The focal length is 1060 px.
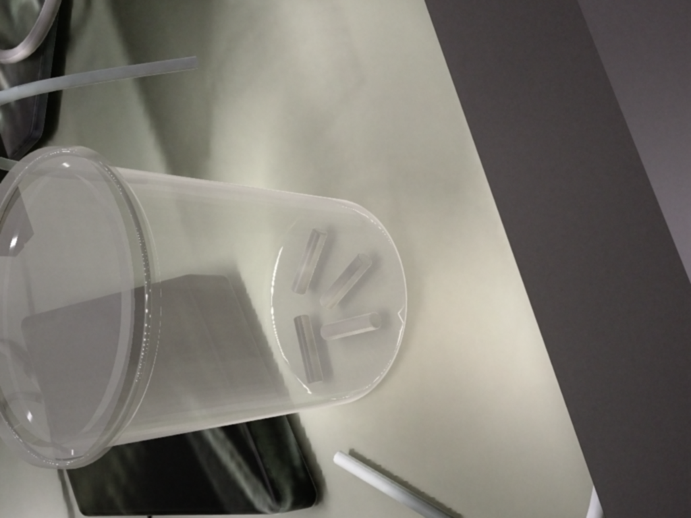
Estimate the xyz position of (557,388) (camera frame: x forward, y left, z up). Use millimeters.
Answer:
(382, -76, -47)

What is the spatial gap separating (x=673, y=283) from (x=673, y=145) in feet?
0.13

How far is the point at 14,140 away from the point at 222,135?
174mm

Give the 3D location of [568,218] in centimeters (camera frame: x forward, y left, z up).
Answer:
(32.8, -6.9, 1.2)

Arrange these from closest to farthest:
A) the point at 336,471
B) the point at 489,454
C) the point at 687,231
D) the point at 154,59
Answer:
the point at 687,231 < the point at 489,454 < the point at 336,471 < the point at 154,59

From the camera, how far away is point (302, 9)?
480 mm

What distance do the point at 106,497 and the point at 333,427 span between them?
14.2 centimetres

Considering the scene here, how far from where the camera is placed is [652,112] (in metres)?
0.30

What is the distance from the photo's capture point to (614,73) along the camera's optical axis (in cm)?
30.8

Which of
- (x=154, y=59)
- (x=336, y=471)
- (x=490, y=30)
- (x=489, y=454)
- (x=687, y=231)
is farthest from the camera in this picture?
(x=154, y=59)

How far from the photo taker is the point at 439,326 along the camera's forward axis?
1.380 ft

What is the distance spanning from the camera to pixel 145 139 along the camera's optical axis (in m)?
0.56

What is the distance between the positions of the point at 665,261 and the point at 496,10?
0.343 ft

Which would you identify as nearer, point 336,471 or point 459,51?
point 459,51

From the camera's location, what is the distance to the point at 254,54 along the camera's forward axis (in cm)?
50.2

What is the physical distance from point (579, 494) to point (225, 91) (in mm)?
259

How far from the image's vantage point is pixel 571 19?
320 millimetres

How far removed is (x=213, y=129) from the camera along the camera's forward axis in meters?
0.52

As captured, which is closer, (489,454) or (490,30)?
(490,30)

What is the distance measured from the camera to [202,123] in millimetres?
529

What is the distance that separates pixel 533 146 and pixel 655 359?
7.9 centimetres

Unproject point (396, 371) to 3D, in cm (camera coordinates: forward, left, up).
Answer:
(43.6, -2.1, -4.6)

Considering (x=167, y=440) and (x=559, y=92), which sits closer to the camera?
(x=559, y=92)
